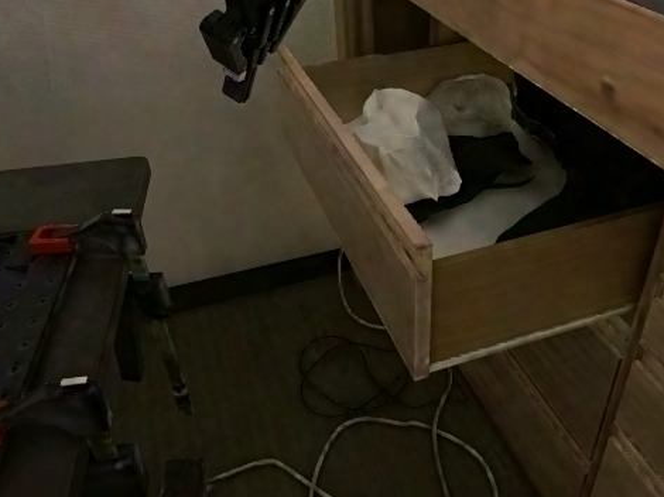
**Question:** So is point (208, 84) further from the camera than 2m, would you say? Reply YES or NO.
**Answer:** NO

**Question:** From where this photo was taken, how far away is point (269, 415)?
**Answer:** Approx. 1.32m

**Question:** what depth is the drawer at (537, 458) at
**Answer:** Approx. 1.11m

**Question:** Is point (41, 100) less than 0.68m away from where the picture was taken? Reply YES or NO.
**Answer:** NO

